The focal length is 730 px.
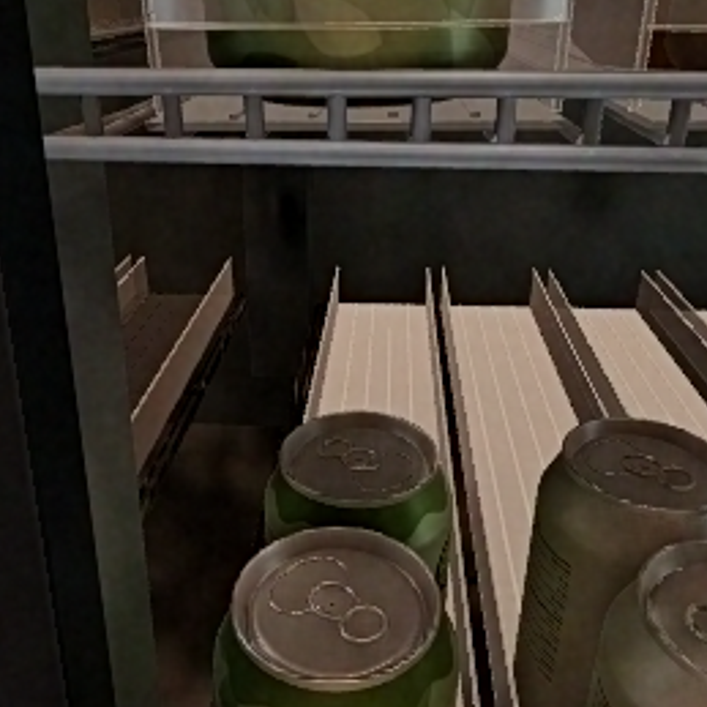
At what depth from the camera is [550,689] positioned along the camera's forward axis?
0.863 feet

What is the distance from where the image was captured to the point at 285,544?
20.6 centimetres

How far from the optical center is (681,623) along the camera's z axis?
0.18 meters

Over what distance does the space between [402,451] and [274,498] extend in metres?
0.05

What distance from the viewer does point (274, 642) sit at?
17.8cm

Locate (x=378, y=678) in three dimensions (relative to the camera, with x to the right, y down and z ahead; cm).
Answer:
(0.5, 7.4, 16.5)

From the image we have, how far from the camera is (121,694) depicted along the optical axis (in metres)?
0.21

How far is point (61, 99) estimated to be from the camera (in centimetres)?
16.7

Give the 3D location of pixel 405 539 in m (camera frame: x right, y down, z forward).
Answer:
(0.016, 0.058, 0.227)

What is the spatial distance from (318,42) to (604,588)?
18.5 centimetres

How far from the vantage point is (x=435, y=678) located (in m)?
0.18

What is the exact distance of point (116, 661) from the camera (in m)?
0.21

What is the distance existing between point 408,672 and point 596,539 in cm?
8.7

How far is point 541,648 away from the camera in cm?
26.1

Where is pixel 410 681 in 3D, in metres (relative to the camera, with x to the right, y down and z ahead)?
(0.013, 0.077, 0.172)
